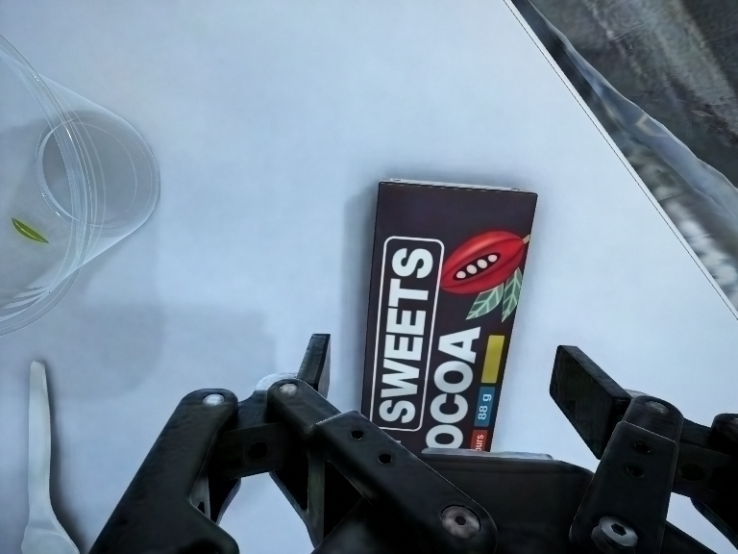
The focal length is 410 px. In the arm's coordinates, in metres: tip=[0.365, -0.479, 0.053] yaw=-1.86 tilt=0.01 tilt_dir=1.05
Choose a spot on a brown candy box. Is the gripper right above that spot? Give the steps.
Brown candy box: pixel (465, 326)
Going straight down, the gripper lands at: (433, 336)
Offset right in the image: about 0.014 m
Offset up in the image: about 0.005 m
Image right, in the arm's axes = (cos(yaw), sin(yaw)) = (cos(-1.86), sin(-1.86)) = (-0.285, -0.958)
Image up, in the arm's axes = (-sin(yaw), cos(yaw)) = (0.958, -0.285)
Move = offset right * image right + offset up * image up = 0.014 * (-0.285, -0.958) + 0.005 * (0.958, -0.285) = (0.001, -0.015) m
Target = tip + move = (0.365, -0.479) + (0.001, -0.015) = (0.366, -0.494) m
Distance to move = sqrt(0.001^2 + (-0.015)^2) = 0.015 m
Lined up (within 0.02 m)? 0.015 < 0.02, so yes
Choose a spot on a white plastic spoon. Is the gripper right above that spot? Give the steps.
White plastic spoon: pixel (42, 533)
Going straight down, the gripper lands at: (433, 336)
Offset right in the image: about -0.209 m
Offset up in the image: about -0.143 m
Image right, in the arm's axes = (cos(yaw), sin(yaw)) = (cos(-1.86), sin(-1.86)) = (-0.285, -0.958)
Image up, in the arm's axes = (-sin(yaw), cos(yaw)) = (0.958, -0.285)
Move = offset right * image right + offset up * image up = -0.209 * (-0.285, -0.958) + (-0.143) * (0.958, -0.285) = (-0.077, 0.241) m
Target = tip + move = (0.365, -0.479) + (-0.077, 0.241) = (0.288, -0.238) m
Distance to move = sqrt((-0.077)^2 + 0.241^2) = 0.253 m
Lined up (within 0.02 m)? 0.253 >= 0.02, so no
